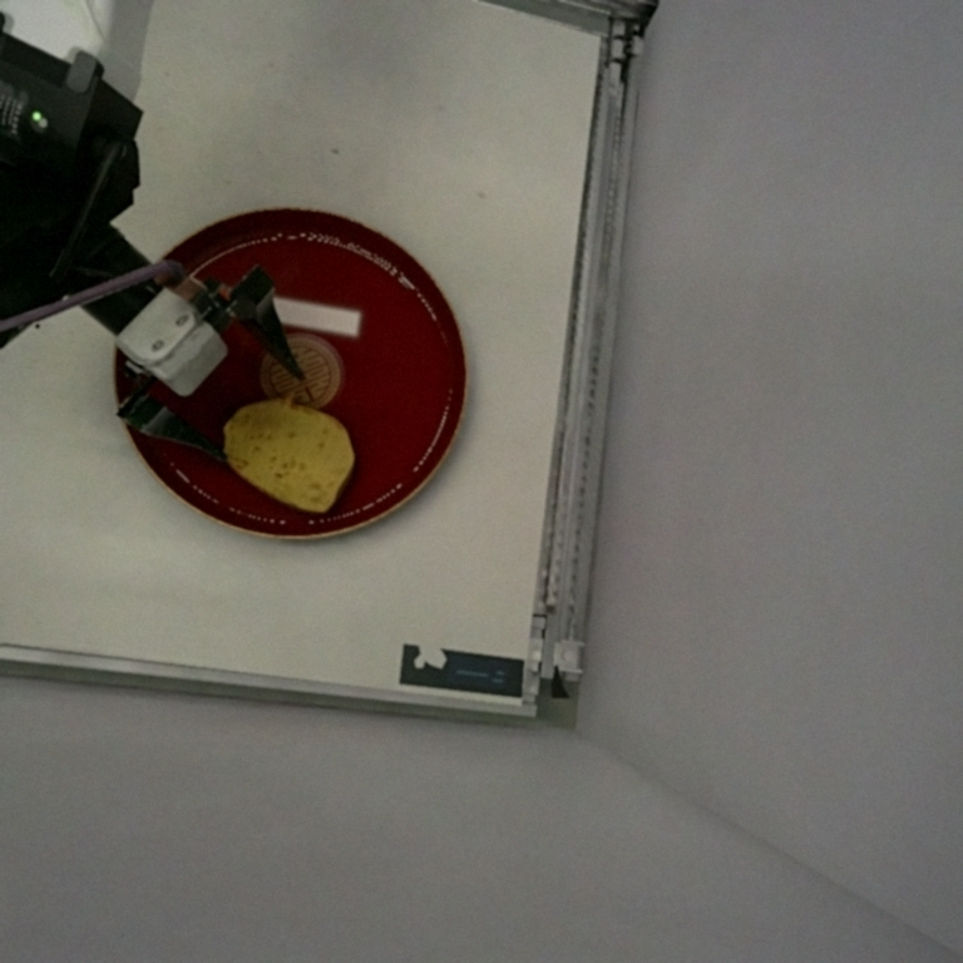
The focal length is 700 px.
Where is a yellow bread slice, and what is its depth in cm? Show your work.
Pixel: (315, 470)
Edge pixels: (233, 415), (347, 484)
Apparent size = √((347 - 233)² + (484 - 415)²) = 133 px
Actual size ≈ 11.2 cm
Depth = focal length × actual size / apparent size = 700 × 11.2 / 133 = 58.9 cm
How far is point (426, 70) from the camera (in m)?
0.714
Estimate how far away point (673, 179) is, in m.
0.662
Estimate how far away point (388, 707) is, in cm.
68.5
